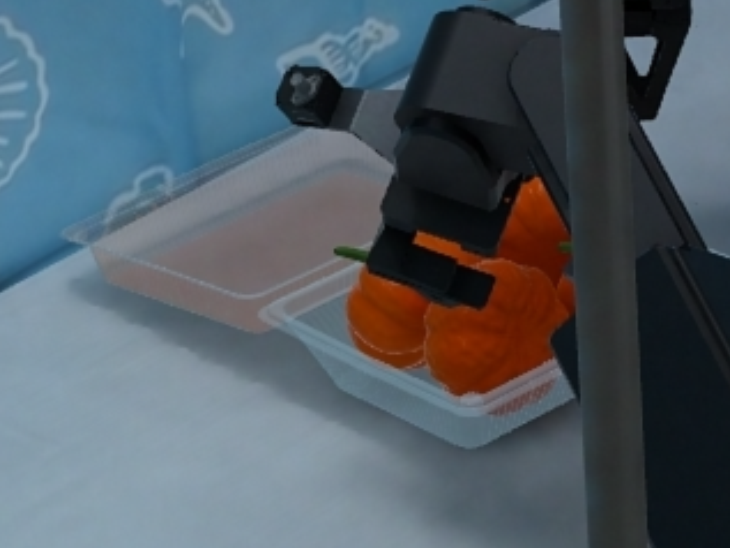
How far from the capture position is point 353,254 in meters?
2.633

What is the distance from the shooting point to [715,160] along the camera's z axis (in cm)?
285.4

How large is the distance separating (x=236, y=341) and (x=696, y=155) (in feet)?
1.149

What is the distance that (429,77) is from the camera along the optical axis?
233.3cm

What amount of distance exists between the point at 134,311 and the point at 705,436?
2.105 ft

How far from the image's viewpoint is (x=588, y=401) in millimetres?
1803

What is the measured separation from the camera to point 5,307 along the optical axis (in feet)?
9.005

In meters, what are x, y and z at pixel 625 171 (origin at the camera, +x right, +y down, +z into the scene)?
(0.099, -0.039, 1.757)

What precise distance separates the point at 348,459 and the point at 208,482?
0.079 metres

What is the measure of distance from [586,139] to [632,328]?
86mm

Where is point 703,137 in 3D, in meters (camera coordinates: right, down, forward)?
(0.212, -0.086, 2.884)

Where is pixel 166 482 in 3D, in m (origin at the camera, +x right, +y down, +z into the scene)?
(-0.110, 0.115, 2.548)

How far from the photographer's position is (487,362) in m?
2.540

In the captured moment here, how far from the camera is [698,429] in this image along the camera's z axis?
2.165 metres

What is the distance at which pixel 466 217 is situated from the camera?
2.417 meters

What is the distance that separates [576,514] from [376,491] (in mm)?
115

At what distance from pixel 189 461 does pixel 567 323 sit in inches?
15.73

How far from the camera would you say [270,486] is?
253.6 cm
